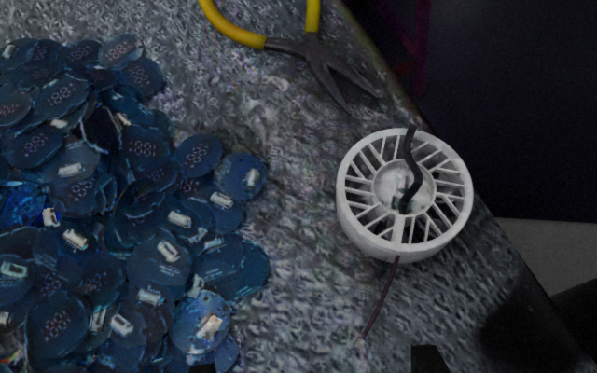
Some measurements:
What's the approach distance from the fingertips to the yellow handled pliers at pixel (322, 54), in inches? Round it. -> 7 in.
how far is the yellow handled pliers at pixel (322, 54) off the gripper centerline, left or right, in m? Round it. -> Right by 0.02 m.
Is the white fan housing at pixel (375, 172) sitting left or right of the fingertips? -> Right.
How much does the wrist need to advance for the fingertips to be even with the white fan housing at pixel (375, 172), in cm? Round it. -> 11 cm.
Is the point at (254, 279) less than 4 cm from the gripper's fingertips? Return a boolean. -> False
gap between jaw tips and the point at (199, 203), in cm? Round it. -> 13 cm.
